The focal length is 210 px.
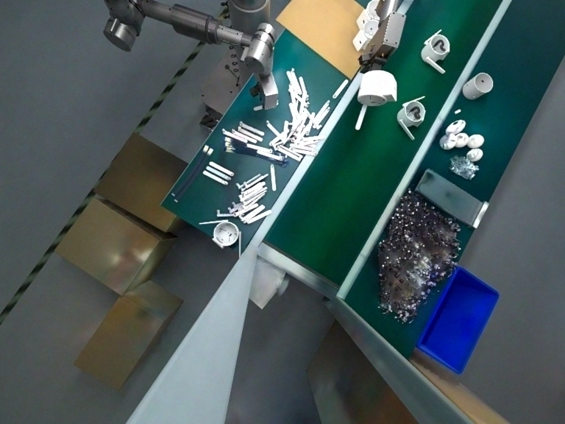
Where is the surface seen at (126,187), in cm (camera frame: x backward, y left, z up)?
(-116.4, 87.1, 13.7)

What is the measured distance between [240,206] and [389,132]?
73.0cm

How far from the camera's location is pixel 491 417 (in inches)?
30.69

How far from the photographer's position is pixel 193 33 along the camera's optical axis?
53.5 cm

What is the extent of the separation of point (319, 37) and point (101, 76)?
1598 mm

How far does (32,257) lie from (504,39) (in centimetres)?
298.4

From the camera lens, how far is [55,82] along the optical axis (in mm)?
1473

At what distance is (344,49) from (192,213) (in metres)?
0.95

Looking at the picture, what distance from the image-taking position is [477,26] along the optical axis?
100.0 cm

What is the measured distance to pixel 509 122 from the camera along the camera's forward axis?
97.8 cm

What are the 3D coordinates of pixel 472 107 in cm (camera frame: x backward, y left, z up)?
(-96.4, -87.7, 48.4)

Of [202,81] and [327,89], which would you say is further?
[202,81]

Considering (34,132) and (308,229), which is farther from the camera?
(34,132)

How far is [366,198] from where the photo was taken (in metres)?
0.90

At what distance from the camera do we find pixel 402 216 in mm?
877

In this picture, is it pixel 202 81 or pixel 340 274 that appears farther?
pixel 202 81

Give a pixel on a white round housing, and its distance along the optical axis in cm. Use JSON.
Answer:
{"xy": [369, 95], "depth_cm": 58.4}

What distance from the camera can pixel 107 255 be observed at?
1142 millimetres
